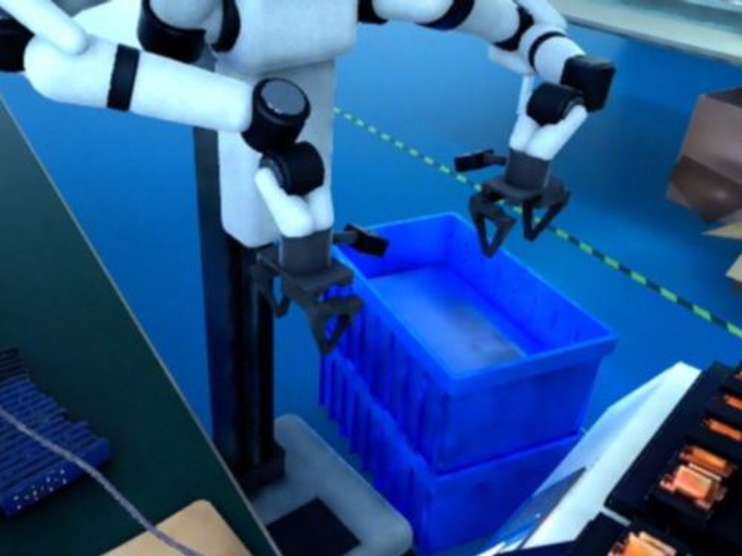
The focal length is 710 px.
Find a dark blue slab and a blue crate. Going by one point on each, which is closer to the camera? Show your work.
Dark blue slab: at (25, 498), depth ≈ 90.5 cm
Blue crate: at (377, 343), depth ≈ 169.2 cm
Compare the depths: 90.5 < 169.2
Closer: dark blue slab
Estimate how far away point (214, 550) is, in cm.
84.3
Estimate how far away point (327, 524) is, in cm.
151.8
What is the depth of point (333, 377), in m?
2.009
